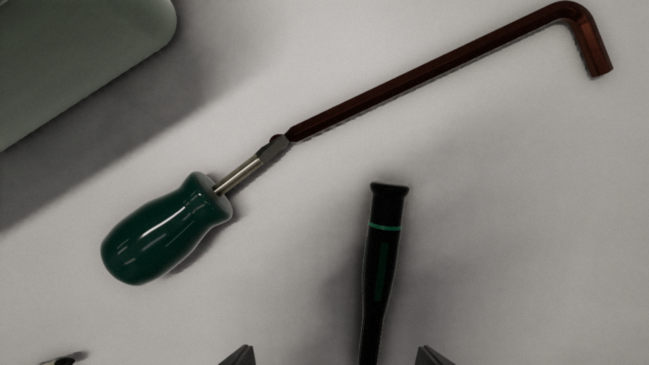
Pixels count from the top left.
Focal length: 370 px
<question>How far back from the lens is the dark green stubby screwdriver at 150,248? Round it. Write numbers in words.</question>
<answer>Sixteen centimetres.</answer>
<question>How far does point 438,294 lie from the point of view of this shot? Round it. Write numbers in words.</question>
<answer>Nineteen centimetres.</answer>
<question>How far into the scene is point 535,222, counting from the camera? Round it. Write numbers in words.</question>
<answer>Nineteen centimetres.</answer>
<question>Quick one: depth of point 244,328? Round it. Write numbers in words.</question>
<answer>Twenty centimetres.</answer>
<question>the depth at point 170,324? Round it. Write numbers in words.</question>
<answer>Twenty centimetres.</answer>
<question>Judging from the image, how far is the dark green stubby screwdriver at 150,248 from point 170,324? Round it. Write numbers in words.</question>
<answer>Six centimetres.</answer>
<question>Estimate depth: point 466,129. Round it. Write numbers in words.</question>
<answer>Eighteen centimetres.</answer>
